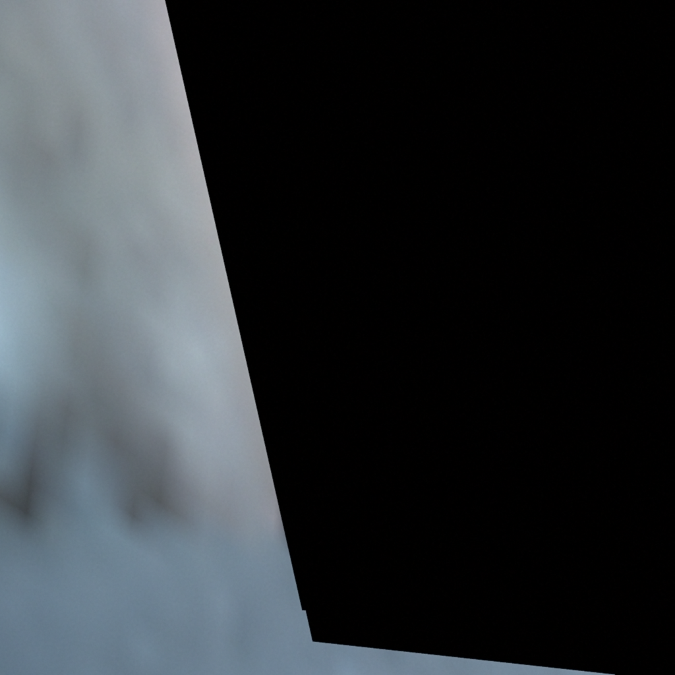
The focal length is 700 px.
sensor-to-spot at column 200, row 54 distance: 3.4 feet
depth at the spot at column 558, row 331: 3.9 feet
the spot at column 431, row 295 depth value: 3.9 feet
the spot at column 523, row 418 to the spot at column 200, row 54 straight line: 2.8 feet
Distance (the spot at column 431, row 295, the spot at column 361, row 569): 2.5 feet
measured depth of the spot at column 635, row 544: 4.7 feet
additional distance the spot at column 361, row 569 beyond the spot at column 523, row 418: 1.1 feet
